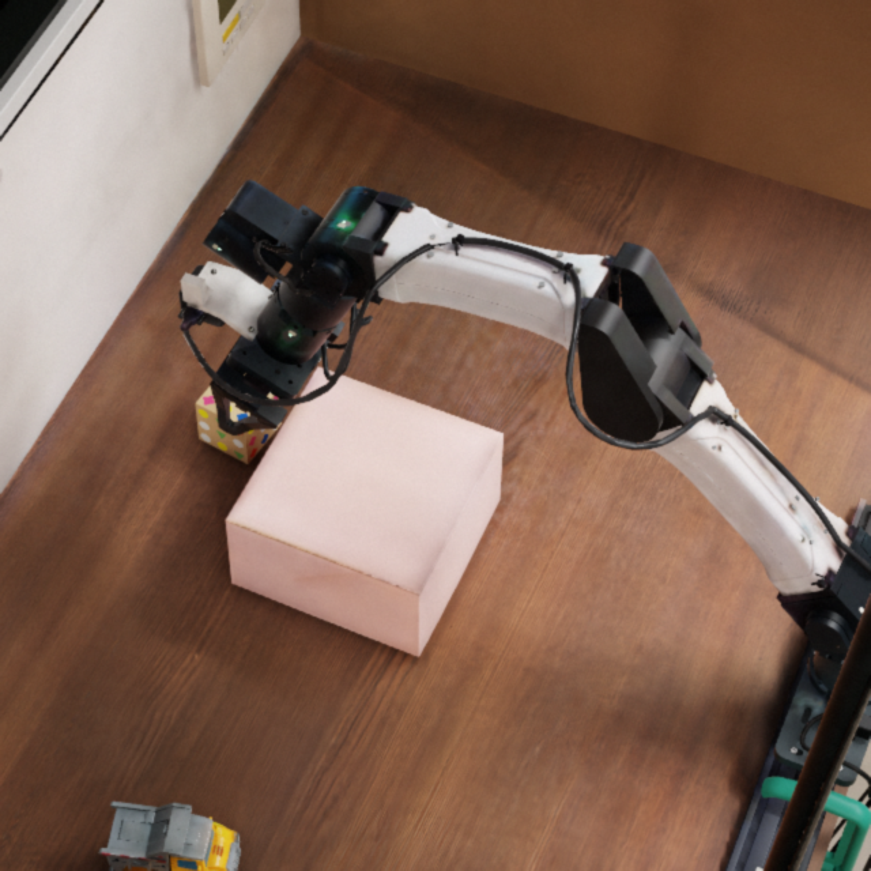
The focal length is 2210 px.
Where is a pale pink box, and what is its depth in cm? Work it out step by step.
Pixel: (327, 490)
Edges: (319, 617), (407, 398)
Size in the image = √((407 − 319)² + (617 − 398)²) = 236 px
Real size ≈ 20.7 cm
Depth = focal length × real size / size in the image = 2210 × 20.7 / 236 = 193.8 cm
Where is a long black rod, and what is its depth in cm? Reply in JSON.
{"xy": [804, 833], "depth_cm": 156.1}
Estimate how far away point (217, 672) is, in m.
1.899
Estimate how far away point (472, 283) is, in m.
1.664
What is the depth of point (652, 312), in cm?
168.4
